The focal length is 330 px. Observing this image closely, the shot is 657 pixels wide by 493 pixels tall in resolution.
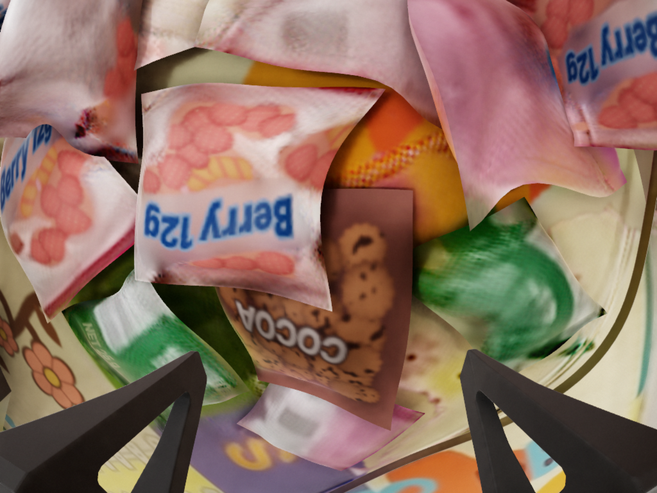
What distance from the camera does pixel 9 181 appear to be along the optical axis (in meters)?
0.10

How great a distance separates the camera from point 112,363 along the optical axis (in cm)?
14.4

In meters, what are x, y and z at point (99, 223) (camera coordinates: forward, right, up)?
(0.122, -0.103, 0.010)

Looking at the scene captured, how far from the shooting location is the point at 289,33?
0.319 ft

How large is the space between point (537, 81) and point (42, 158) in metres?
0.21

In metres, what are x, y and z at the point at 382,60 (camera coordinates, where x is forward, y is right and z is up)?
(0.105, 0.020, 0.068)

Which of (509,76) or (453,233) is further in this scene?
(453,233)

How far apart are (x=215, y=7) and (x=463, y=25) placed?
8.9cm

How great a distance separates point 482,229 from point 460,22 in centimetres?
8.8

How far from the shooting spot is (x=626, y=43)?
0.06 meters

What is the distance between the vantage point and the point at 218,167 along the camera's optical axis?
0.351ft

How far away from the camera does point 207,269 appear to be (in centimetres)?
11.4

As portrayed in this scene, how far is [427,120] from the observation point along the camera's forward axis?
0.402ft

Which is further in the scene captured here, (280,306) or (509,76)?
(280,306)

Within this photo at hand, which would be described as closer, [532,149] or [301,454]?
[532,149]

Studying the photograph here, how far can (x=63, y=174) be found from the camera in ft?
0.37

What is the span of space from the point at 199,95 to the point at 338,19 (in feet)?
0.20
